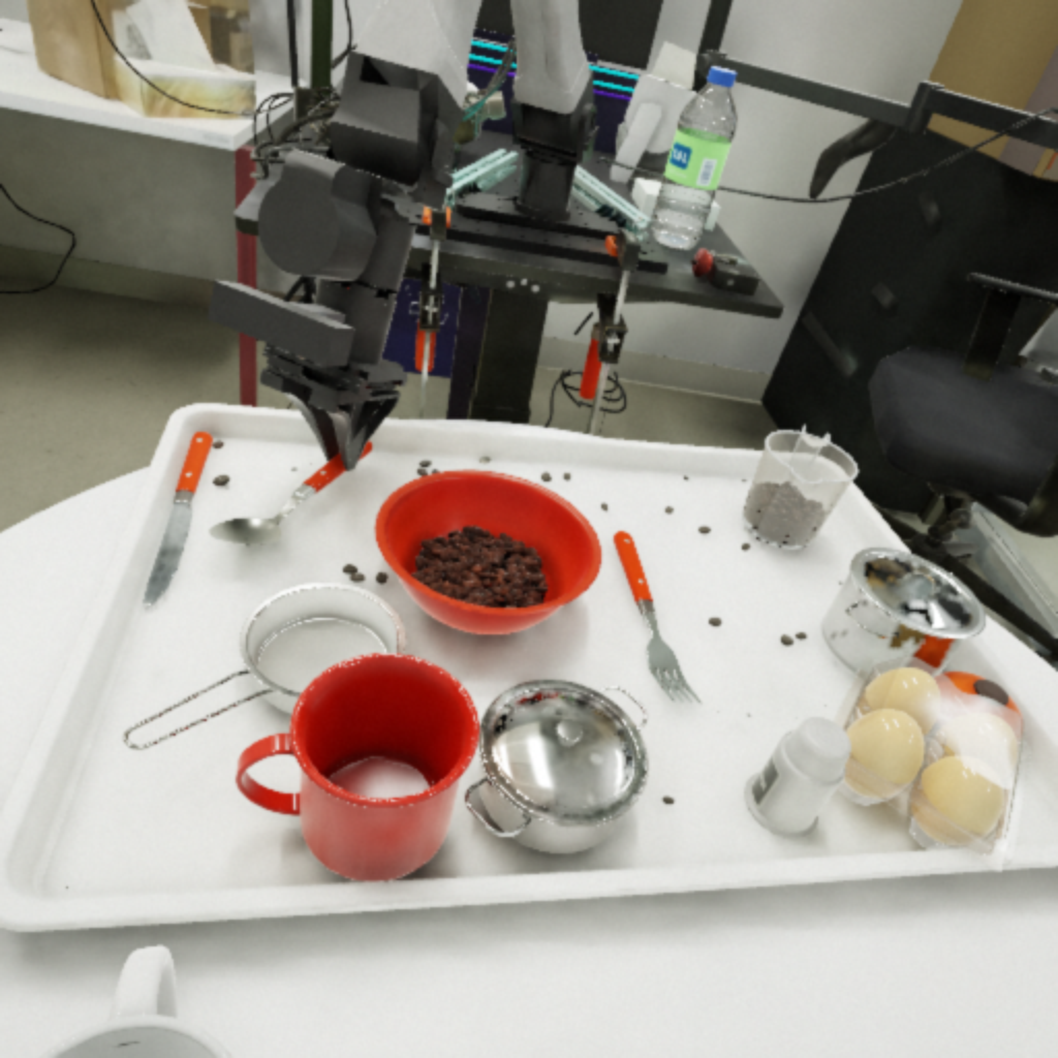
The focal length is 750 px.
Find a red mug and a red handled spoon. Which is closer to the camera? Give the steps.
Red mug: pixel (412, 761), depth ≈ 44.1 cm
Red handled spoon: pixel (234, 534), depth ≈ 54.9 cm
Compare the depths: 44.1 < 54.9
Closer to the camera: red mug
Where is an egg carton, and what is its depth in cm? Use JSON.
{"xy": [955, 747], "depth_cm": 43.7}
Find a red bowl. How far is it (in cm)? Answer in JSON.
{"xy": [434, 513], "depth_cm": 59.1}
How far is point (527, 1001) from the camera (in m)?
0.360
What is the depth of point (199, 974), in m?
0.343
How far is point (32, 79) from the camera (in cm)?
152.7
